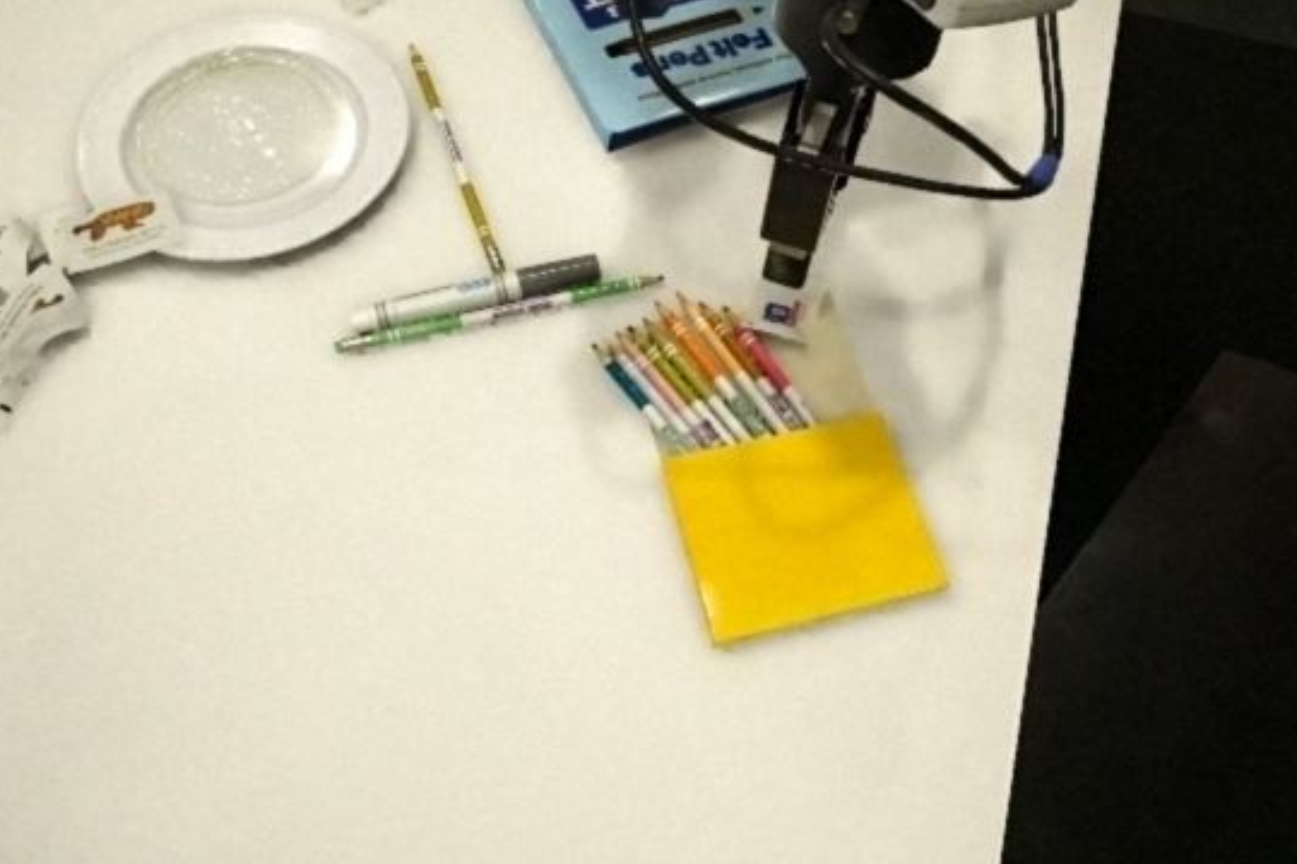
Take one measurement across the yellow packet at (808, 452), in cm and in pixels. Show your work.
Physical size ≈ 12.0 cm
Edge pixels: (669, 494), (887, 430)
Apparent size = √((887 − 669)² + (494 − 430)²) = 227 px
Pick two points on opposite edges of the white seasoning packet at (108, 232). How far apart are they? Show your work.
Physical size ≈ 6.2 cm
Edge pixels: (62, 246), (175, 212)
Apparent size = √((175 − 62)² + (246 − 212)²) = 118 px
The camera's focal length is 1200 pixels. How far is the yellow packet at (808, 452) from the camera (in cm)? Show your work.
Distance = focal length × physical size ÷ apparent size = 1200 × 12.0 ÷ 227 = 63.4 cm
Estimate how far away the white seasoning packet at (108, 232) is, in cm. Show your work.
Distance = focal length × physical size ÷ apparent size = 1200 × 6.2 ÷ 118 = 63.1 cm
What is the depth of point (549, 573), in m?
0.583
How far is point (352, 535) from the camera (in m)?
0.587
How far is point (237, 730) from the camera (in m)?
0.537
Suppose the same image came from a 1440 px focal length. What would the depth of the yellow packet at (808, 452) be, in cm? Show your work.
Distance = focal length × physical size ÷ apparent size = 1440 × 12.0 ÷ 227 = 76.1 cm
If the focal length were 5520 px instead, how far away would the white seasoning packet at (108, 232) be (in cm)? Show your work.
Distance = focal length × physical size ÷ apparent size = 5520 × 6.2 ÷ 118 = 290.0 cm
